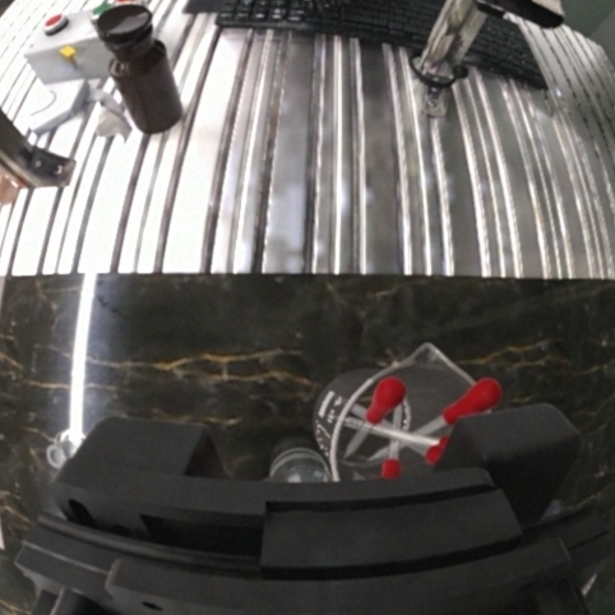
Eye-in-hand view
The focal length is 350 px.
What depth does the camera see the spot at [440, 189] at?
roughly 31.4 centimeters

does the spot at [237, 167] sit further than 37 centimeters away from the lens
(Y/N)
N

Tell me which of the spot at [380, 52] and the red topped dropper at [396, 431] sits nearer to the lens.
the red topped dropper at [396, 431]

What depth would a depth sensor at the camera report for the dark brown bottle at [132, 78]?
roughly 20.6 centimeters

